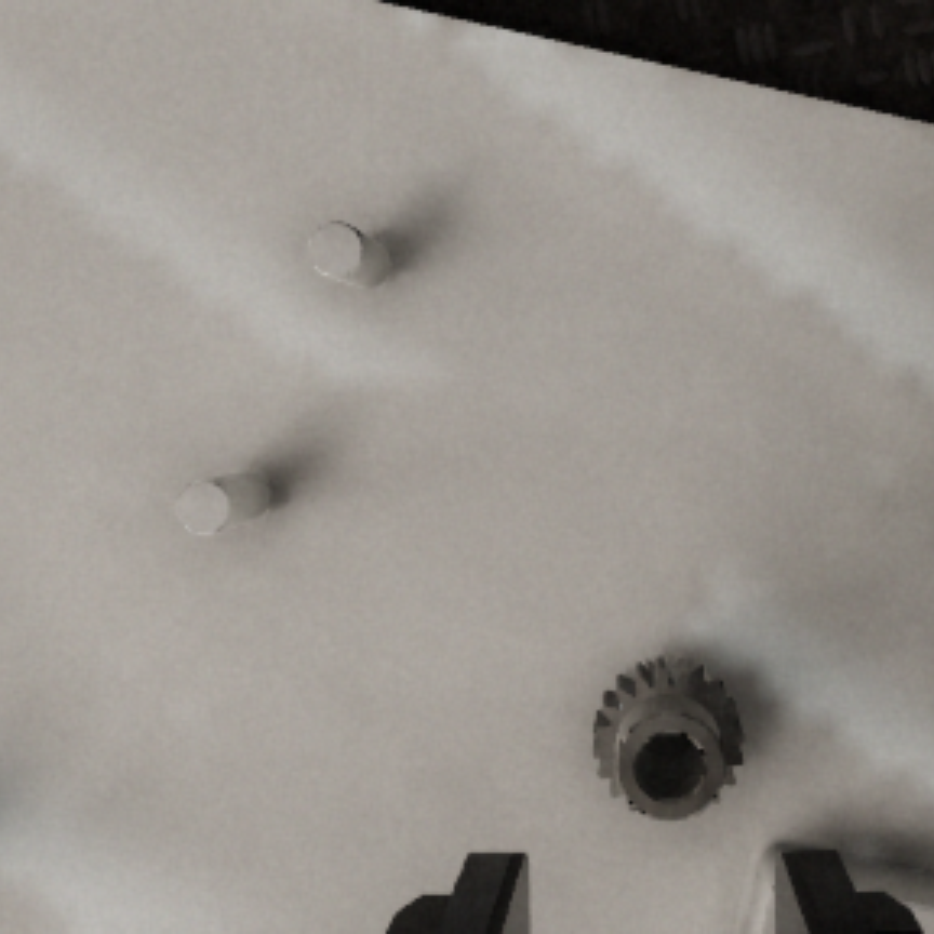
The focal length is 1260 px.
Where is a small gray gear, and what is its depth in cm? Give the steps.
Position in the image: (650, 698)
Opposite edges: (594, 737), (745, 737)
Size in pixels = 745 - 594 = 151 px
Real size ≈ 2.2 cm
Distance = focal length * real size / size in pixels = 1260 * 2.2 / 151 = 18.4 cm
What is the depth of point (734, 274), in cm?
19.0
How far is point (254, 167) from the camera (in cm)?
18.9
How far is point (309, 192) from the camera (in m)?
0.189
